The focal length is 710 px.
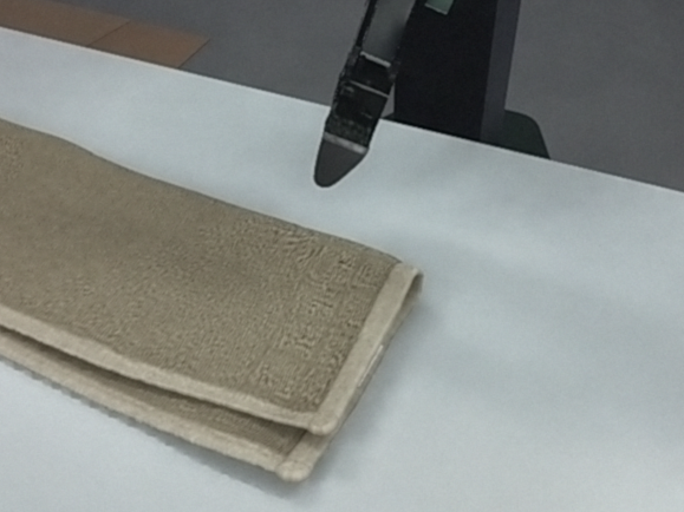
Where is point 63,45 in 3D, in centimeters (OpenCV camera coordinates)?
(-27.2, -20.6, 72.4)

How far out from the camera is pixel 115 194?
53.8cm

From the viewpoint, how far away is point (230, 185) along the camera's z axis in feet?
1.84

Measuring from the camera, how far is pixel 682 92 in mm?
1993

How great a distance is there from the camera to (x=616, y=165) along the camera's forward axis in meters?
1.78

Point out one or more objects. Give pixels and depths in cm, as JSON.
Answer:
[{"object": "long brown towel", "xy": [12, 244], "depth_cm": 50.9}]

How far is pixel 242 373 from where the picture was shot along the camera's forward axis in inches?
16.72

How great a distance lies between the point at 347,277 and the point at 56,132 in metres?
0.32

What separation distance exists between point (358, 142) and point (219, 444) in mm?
184

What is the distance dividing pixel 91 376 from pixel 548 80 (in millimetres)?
1879

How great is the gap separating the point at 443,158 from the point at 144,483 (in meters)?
0.34

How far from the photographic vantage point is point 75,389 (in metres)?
0.43

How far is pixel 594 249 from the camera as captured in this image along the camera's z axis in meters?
0.50

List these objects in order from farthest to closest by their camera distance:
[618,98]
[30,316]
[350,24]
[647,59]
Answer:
[350,24], [647,59], [618,98], [30,316]

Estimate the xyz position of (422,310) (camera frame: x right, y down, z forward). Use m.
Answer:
(0.053, 0.036, 0.464)

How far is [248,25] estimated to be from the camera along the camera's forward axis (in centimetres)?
231.7

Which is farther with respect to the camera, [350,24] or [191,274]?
[350,24]

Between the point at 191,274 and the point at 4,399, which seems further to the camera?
the point at 191,274
